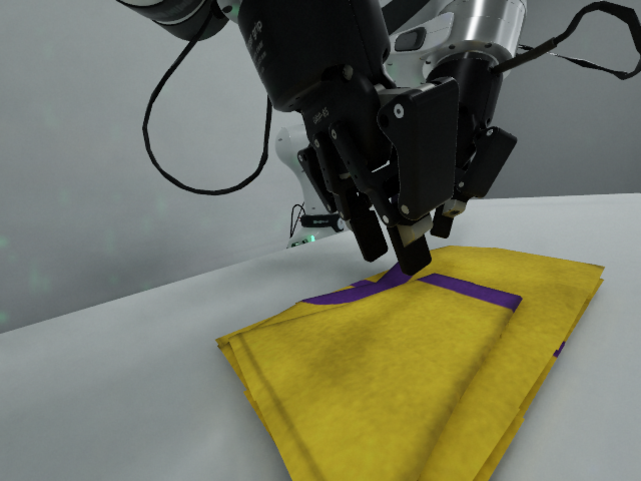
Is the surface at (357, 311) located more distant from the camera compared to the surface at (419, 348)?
Yes.
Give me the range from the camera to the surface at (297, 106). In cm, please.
16.6 centimeters.
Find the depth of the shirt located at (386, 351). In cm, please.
12.8 centimeters.
